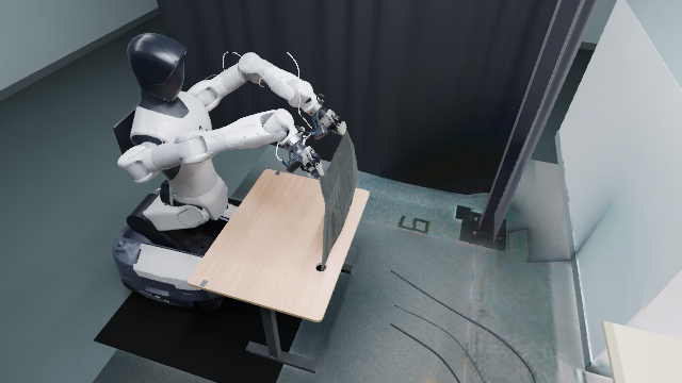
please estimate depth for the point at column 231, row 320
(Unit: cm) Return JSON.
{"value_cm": 228}
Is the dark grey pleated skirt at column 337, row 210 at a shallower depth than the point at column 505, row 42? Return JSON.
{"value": true}
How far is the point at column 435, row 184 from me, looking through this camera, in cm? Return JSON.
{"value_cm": 302}
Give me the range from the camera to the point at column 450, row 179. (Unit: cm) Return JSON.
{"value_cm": 295}
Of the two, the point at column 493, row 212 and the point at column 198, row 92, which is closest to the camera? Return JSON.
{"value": "point at column 198, row 92"}
